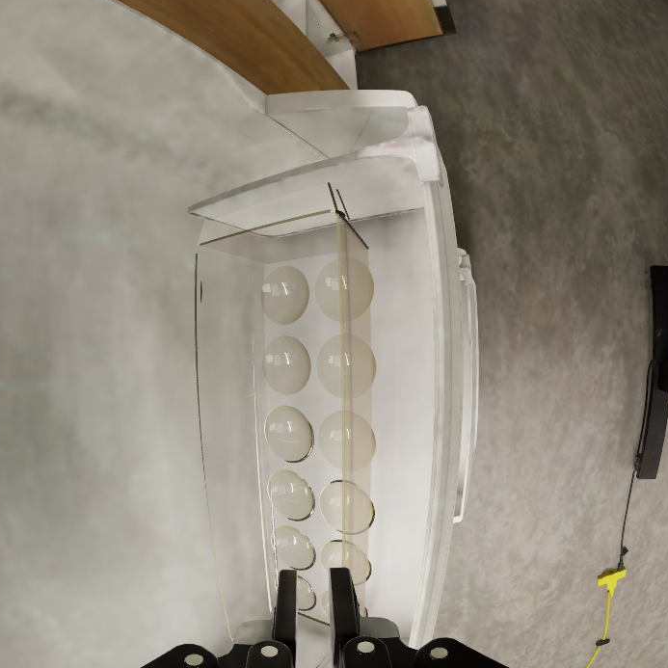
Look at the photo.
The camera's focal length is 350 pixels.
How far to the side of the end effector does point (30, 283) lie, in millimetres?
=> left: 147 mm
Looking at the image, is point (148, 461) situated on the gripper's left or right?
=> left
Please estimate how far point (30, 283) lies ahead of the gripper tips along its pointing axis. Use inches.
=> 1.2 in
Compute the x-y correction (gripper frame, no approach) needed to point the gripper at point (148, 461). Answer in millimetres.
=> left: 106 mm; up: 15 mm
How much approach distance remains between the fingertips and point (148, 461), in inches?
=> 3.6 in
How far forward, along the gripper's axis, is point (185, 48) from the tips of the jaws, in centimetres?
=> 1.5 cm
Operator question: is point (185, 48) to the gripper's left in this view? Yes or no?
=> yes
